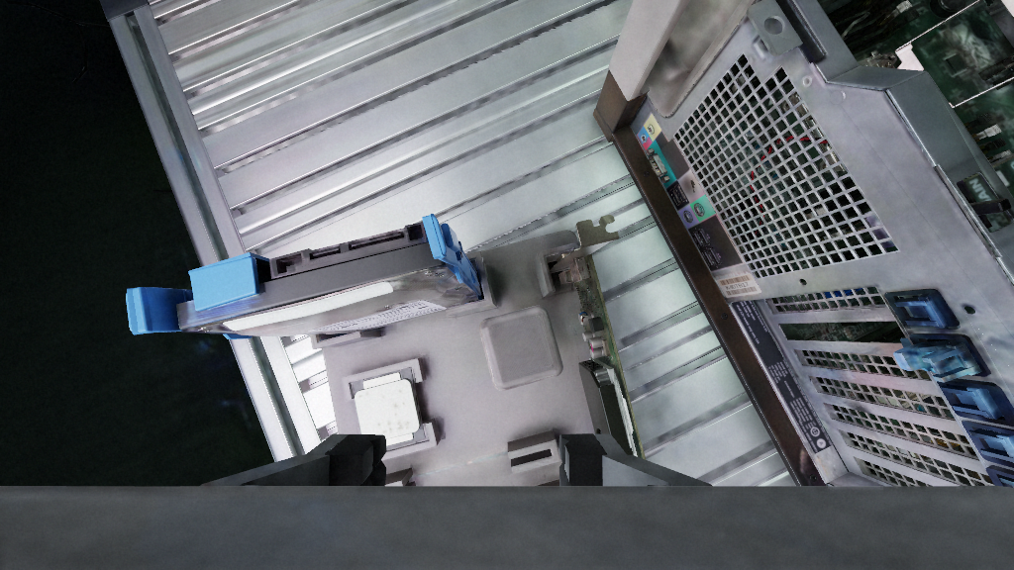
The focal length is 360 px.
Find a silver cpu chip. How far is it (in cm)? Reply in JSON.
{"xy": [378, 412], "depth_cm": 26.3}
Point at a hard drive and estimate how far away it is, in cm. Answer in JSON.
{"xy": [312, 303], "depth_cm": 13.6}
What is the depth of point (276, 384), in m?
0.30
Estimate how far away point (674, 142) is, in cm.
24.6
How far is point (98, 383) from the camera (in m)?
1.11
